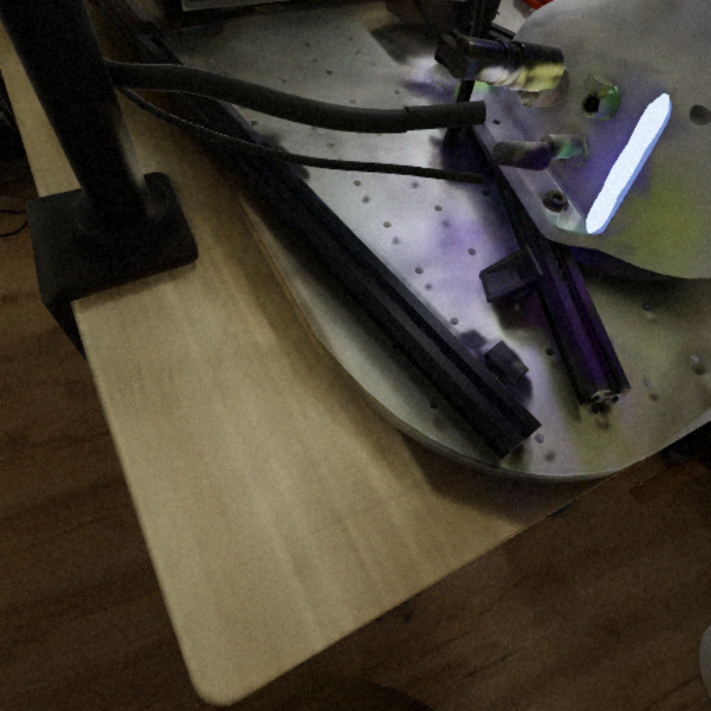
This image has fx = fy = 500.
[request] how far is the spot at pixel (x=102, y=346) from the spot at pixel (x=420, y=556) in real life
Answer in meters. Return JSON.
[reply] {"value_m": 0.199}
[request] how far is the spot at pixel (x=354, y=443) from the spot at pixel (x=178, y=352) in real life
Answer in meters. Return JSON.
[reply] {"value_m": 0.110}
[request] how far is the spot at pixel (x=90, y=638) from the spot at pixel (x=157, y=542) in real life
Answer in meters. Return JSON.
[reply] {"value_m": 0.845}
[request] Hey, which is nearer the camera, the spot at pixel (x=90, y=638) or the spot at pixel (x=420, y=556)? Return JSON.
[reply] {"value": "spot at pixel (x=420, y=556)"}
